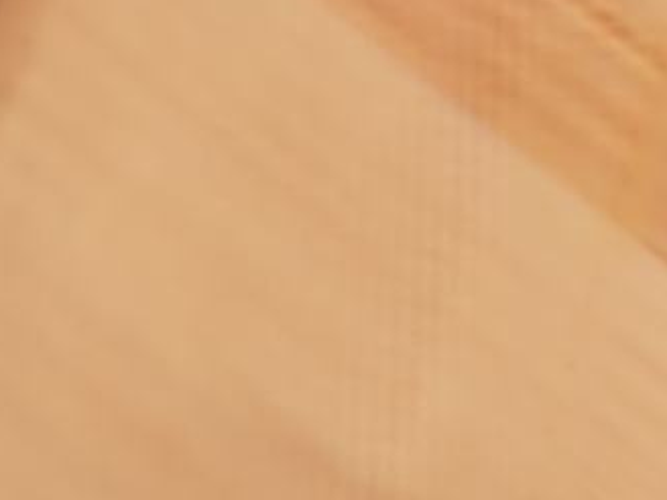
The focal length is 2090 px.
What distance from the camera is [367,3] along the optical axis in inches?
6.85

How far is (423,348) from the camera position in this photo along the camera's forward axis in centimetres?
17.0

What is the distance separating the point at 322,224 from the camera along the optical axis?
17.1 centimetres

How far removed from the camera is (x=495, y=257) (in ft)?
0.560

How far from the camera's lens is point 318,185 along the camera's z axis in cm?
17.2

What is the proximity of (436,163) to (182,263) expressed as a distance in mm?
22

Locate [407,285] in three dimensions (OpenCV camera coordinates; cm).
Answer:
(0.6, 0.3, 17.1)

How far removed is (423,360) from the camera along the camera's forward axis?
17.0 centimetres

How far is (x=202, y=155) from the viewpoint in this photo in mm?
172

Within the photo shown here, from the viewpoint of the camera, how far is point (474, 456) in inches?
6.63

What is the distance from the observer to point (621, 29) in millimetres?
173

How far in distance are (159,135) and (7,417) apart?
0.087ft

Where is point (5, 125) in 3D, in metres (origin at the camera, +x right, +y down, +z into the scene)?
(-0.027, -0.010, 0.173)

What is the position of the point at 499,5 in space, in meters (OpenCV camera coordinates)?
(0.014, -0.020, 0.174)
